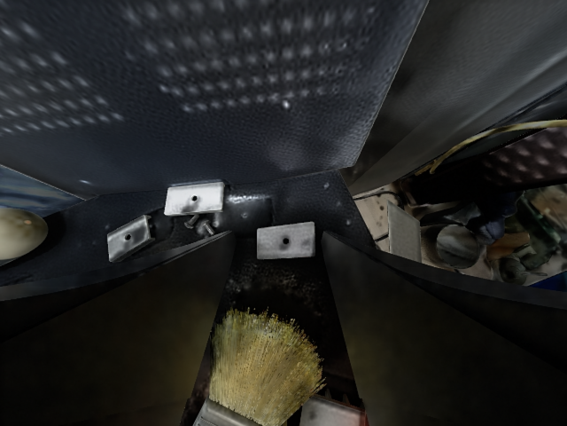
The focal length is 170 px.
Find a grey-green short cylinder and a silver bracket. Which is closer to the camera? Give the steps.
Grey-green short cylinder: at (514, 271), depth ≈ 42.7 cm
Silver bracket: at (181, 194), depth ≈ 11.0 cm
Comparison: 11.0 < 42.7
Closer to the camera: silver bracket
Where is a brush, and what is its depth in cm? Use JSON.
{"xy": [267, 381], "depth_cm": 7.9}
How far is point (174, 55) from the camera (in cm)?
5.4
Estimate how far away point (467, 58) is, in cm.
10.5
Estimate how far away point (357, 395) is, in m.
0.10
